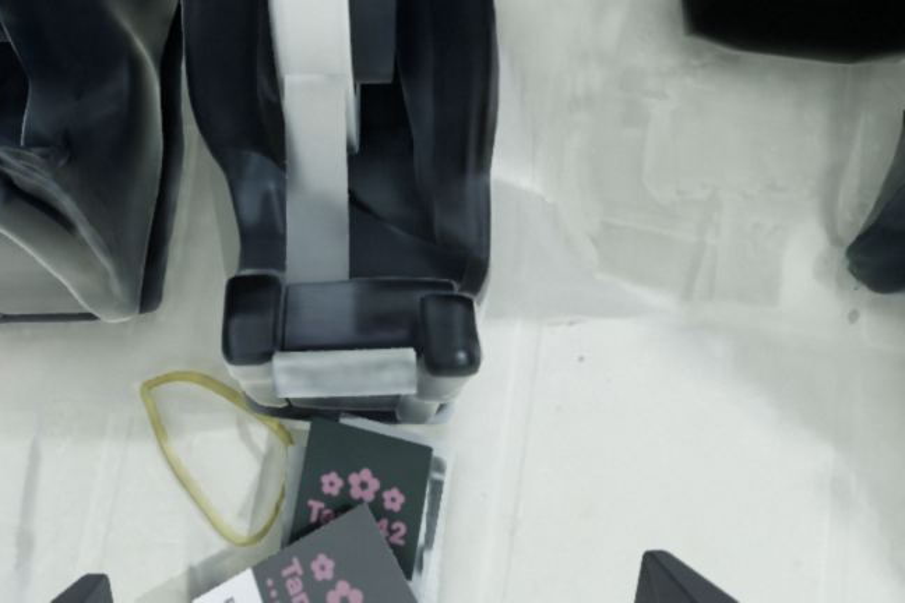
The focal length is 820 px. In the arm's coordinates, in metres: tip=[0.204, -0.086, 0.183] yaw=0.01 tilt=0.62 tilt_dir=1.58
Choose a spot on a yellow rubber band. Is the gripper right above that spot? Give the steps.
Yellow rubber band: at (190, 482)
Going straight down, the gripper lands at: (369, 513)
Gap right in the picture ≈ -0.056 m
Gap up in the picture ≈ 0.009 m
Picture right, in the arm's axes = (cos(yaw), sin(yaw)) = (cos(0.01), sin(0.01)) = (1.000, 0.010)
Picture up, in the arm's axes = (-sin(yaw), cos(yaw)) = (-0.010, 1.000)
Move = gap right × picture right + gap up × picture up = -0.056 × (1.000, 0.010) + 0.009 × (-0.010, 1.000) = (-0.056, 0.008) m
New position = tip + move = (0.204, -0.086) + (-0.056, 0.008) = (0.148, -0.078) m
Distance to move = √((-0.056)² + 0.008²) = 0.057 m
Lined up (within 0.02 m)? 0.057 ≥ 0.02, so no
